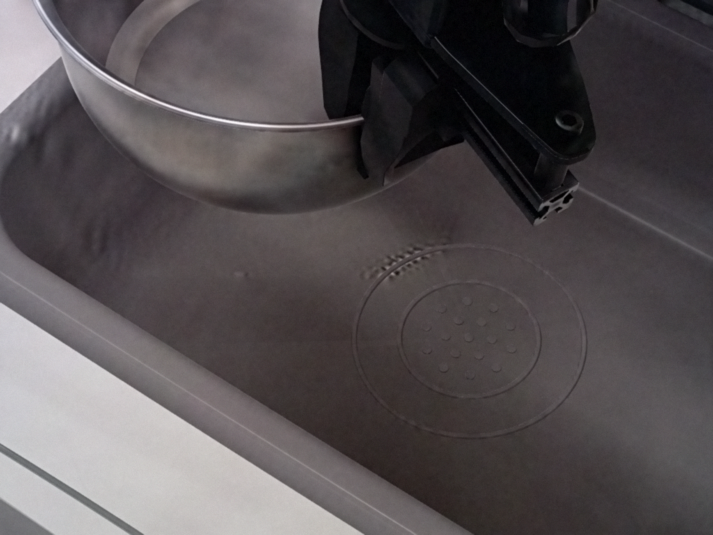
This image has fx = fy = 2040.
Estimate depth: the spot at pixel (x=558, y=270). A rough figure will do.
59 centimetres

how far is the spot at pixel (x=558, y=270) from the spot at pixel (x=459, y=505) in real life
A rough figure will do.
8 centimetres

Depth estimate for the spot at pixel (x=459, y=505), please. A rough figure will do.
54 centimetres

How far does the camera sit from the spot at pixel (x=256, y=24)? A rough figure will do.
53 centimetres

